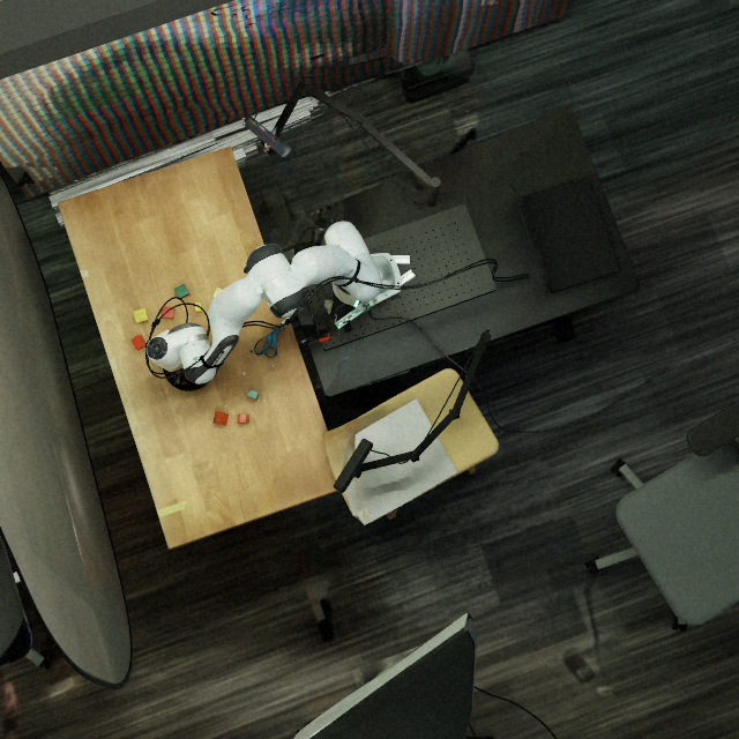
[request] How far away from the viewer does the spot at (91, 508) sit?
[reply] around 4.9m
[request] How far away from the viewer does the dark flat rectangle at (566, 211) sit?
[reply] around 4.5m
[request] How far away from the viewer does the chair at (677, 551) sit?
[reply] around 4.5m
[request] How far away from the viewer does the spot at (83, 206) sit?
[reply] around 4.5m
